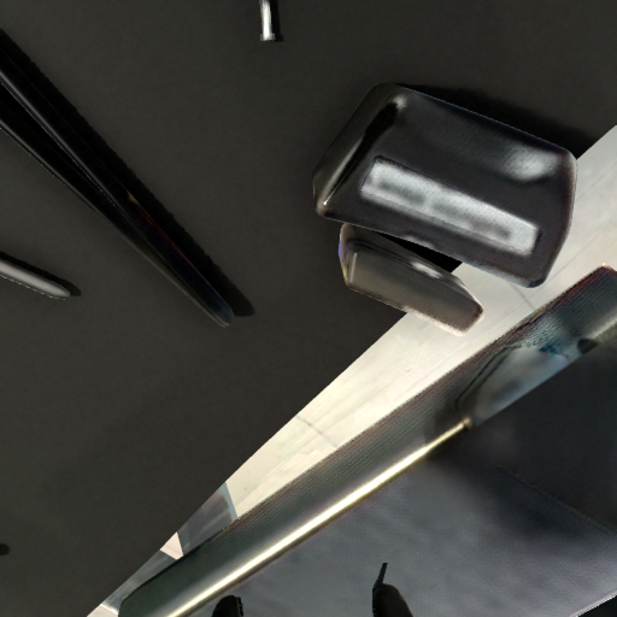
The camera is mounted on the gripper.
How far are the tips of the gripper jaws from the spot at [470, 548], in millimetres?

98 mm.

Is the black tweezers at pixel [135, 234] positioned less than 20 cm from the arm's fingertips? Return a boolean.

True

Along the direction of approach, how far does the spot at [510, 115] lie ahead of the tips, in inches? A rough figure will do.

4 in.

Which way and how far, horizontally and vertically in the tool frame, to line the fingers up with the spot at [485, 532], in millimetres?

Right 54 mm, down 48 mm.

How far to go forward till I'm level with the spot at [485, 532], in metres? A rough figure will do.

0.06 m.

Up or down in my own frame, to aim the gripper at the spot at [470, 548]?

Down.

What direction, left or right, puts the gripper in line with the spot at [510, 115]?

Right.

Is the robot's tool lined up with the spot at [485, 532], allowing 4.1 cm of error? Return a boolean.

False

